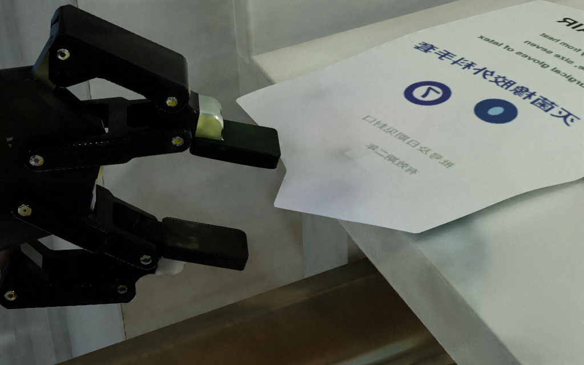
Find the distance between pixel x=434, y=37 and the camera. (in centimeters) About 76.2 cm
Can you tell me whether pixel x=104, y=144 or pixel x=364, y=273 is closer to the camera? Pixel x=104, y=144
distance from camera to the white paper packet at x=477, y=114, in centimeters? About 70.0 cm
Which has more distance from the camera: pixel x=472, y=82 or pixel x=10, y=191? Pixel x=472, y=82
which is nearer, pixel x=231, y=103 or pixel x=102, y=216 Pixel x=102, y=216
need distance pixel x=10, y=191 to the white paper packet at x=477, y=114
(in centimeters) About 21.7 cm
